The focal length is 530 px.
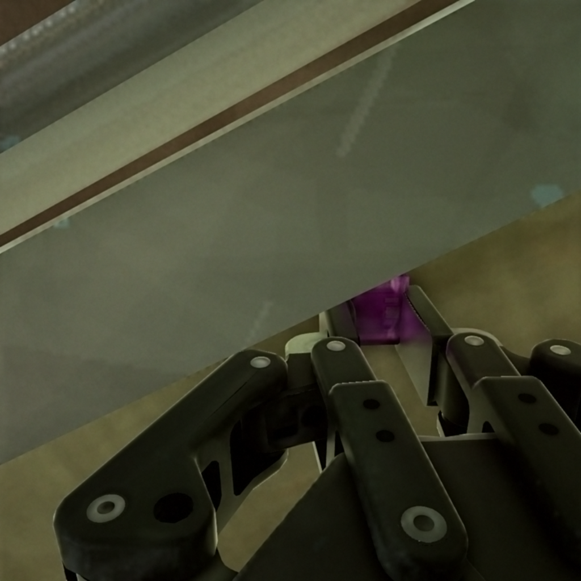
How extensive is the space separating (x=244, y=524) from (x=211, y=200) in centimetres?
19.7

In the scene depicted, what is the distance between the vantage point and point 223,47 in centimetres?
4.1

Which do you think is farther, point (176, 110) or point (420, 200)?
point (176, 110)

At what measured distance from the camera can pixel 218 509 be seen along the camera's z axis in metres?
0.104

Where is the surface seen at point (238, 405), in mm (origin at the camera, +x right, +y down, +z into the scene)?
(-10, 23, 106)

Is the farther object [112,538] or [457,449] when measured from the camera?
[457,449]

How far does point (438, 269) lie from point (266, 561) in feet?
0.420

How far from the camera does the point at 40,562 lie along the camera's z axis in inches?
8.49

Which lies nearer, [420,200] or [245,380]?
[420,200]

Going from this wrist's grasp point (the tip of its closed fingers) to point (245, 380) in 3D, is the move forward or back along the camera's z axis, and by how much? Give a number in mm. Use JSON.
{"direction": "back", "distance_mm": 60}

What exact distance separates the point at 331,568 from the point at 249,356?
0.056 m

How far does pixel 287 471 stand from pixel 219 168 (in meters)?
0.180

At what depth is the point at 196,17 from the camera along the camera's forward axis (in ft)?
0.106

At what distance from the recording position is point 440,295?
18.4 centimetres

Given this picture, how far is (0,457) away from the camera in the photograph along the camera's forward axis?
0.053 meters

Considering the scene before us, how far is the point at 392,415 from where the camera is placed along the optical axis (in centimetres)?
9.3

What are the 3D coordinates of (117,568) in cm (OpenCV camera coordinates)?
(-2.5, 4.0, 7.6)

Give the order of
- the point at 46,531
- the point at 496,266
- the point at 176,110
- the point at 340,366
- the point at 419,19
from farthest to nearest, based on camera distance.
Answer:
1. the point at 419,19
2. the point at 46,531
3. the point at 496,266
4. the point at 340,366
5. the point at 176,110

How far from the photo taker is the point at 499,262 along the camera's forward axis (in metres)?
0.181

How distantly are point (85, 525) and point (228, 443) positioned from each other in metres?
0.033

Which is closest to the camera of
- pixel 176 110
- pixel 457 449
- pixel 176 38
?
pixel 176 38

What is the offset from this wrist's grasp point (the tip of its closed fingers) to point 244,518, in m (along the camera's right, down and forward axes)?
(-0.044, 0.083, 0.040)

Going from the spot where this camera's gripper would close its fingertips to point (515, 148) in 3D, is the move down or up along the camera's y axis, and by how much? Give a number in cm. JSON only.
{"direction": "up", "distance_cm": 2.0}

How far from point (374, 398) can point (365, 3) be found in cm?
6.5

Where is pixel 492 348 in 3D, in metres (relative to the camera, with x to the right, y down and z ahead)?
(0.047, 0.013, 0.123)

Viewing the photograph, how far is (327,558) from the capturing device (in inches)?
2.89

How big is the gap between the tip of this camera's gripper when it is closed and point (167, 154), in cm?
66.3
